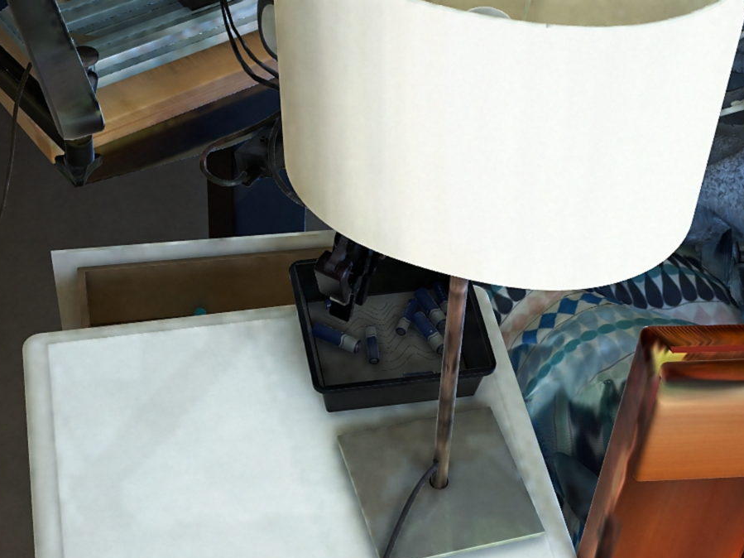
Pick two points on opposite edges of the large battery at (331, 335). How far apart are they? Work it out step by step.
Actual size ~ 5.1 cm
Endpoints: (312, 327), (359, 347)
Apparent size = sqrt((359 - 312)**2 + (347 - 327)**2) = 51 px
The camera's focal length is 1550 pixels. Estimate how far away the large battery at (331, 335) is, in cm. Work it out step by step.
Distance from the camera = focal length * actual size / apparent size = 1550 * 5.1 / 51 = 155.0 cm
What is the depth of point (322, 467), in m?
1.407
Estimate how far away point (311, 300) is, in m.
1.538
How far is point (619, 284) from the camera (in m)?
1.664
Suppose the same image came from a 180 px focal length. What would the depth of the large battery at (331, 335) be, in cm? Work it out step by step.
Distance from the camera = focal length * actual size / apparent size = 180 * 5.1 / 51 = 18.0 cm
